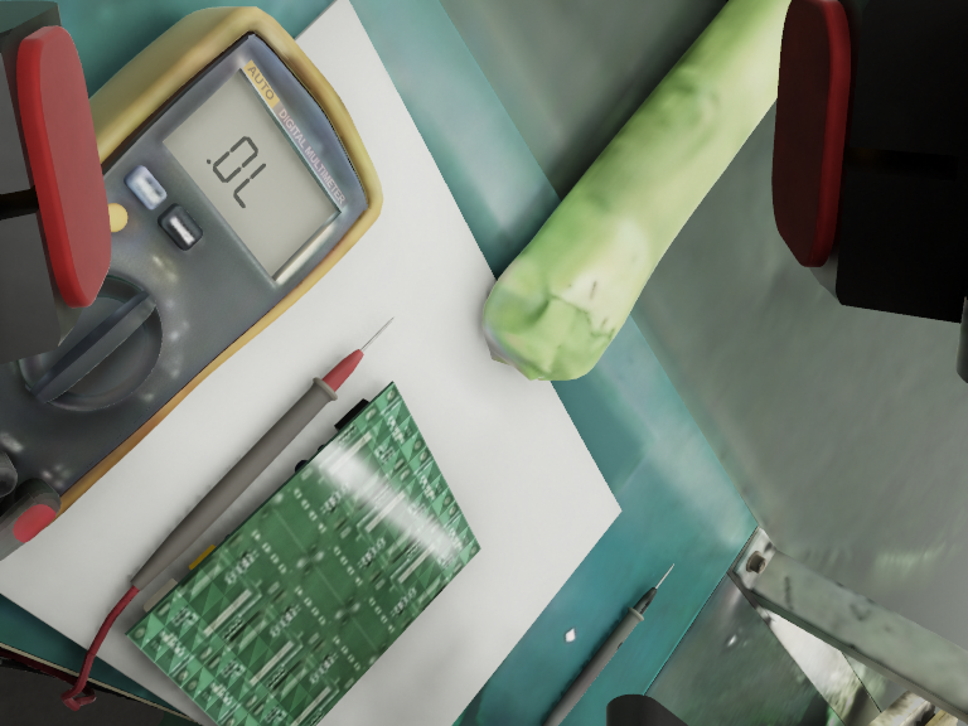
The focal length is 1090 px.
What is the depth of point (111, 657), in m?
0.430
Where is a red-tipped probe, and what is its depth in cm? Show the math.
Location: (185, 532)
Edges: (131, 582), (391, 322)
Apparent size = sqrt((391 - 131)^2 + (582 - 322)^2) = 368 px
Actual size ≈ 14.5 cm
Distance from the camera = focal length * actual size / apparent size = 1090 * 14.5 / 368 = 42.9 cm
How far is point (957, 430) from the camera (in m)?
1.074
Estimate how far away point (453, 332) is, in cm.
50.1
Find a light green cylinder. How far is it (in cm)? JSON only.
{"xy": [666, 172], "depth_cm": 51.4}
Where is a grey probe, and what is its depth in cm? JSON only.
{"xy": [643, 604], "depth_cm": 71.9}
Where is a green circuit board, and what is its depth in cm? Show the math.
Location: (271, 610)
Edges: (191, 700), (439, 467)
Apparent size = sqrt((439 - 191)^2 + (700 - 467)^2) = 340 px
Actual size ≈ 14.6 cm
Distance from the camera = focal length * actual size / apparent size = 1090 * 14.6 / 340 = 46.8 cm
